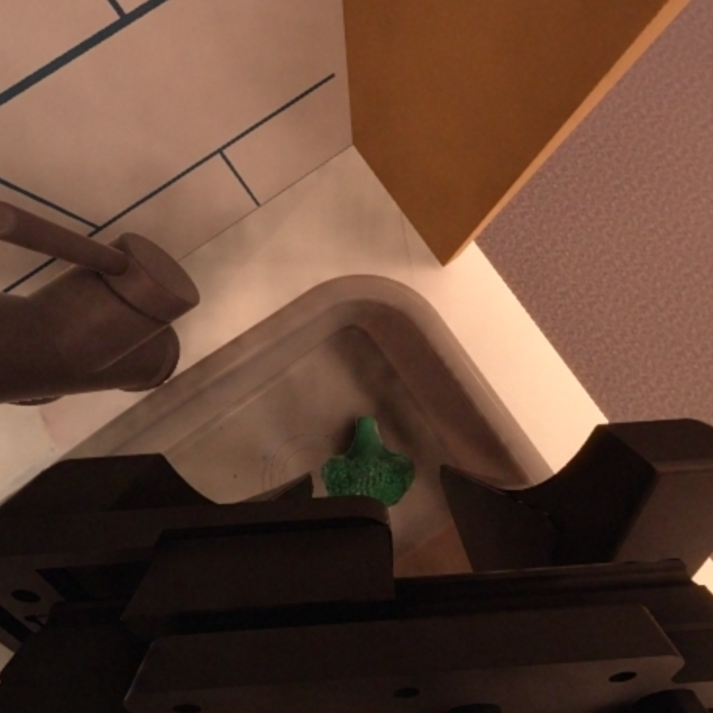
What's the depth to the green toy vegetable at (390, 476) (millimeters)?

150

is the spot at pixel (674, 325) closer than 1500mm to the camera

Yes.

Say which is nearer to the lens: the spot at pixel (266, 468) or the spot at pixel (202, 139).

spot at pixel (202, 139)

Camera-to-tap lever at (134, 275) range (millimeters)?

80

Depth reading at the spot at pixel (685, 314) (millimeters)?

724

At what distance from the camera does the spot at pixel (457, 652) appear (millimeters)?

26

